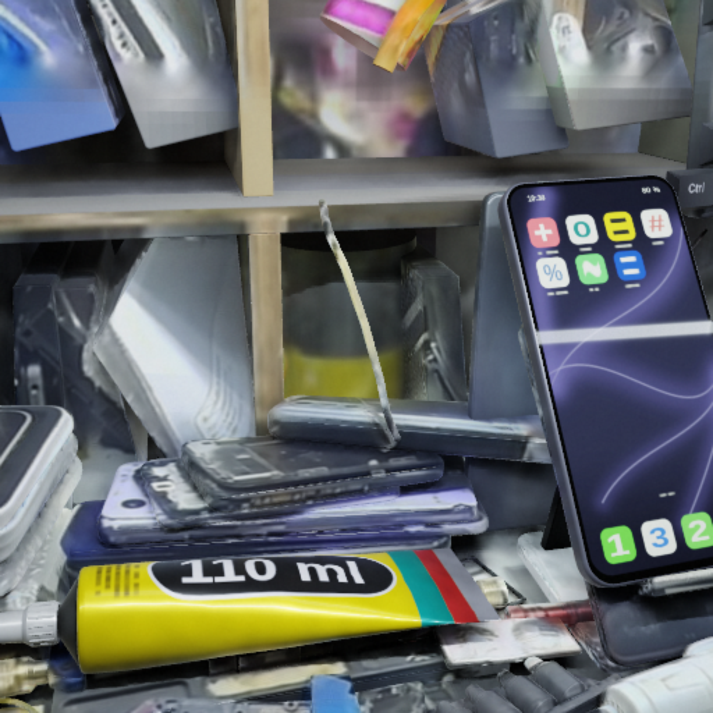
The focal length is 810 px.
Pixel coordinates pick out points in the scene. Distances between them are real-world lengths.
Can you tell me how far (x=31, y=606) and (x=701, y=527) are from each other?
0.234 metres

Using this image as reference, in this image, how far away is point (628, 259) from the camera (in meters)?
0.316

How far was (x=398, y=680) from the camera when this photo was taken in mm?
285

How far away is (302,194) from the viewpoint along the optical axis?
1.257 ft

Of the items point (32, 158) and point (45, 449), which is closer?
point (45, 449)

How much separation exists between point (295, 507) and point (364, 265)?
151 mm

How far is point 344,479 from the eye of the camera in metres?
0.343

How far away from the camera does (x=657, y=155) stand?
52.3cm

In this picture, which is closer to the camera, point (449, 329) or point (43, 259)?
point (43, 259)

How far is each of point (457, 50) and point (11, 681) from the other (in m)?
0.334

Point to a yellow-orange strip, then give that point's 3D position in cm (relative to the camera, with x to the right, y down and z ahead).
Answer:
(398, 35), at (1.9, -14.3, 36.2)

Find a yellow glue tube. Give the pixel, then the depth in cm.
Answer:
[229, 603], 27.3 cm

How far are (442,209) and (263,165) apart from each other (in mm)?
84

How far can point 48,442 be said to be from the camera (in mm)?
313

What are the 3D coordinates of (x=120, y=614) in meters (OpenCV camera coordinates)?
(-0.077, 0.084, 0.266)

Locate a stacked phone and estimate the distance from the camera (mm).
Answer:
(124, 517), 337 mm

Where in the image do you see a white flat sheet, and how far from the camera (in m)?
[148,353], 0.366 m

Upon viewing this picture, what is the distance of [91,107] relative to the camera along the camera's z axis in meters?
0.352

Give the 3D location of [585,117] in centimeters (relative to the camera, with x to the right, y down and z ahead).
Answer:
(10.8, -11.2, 38.3)

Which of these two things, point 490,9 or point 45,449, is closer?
point 45,449

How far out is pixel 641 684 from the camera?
260mm

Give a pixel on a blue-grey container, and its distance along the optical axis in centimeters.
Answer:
[510,88], 39.1 centimeters
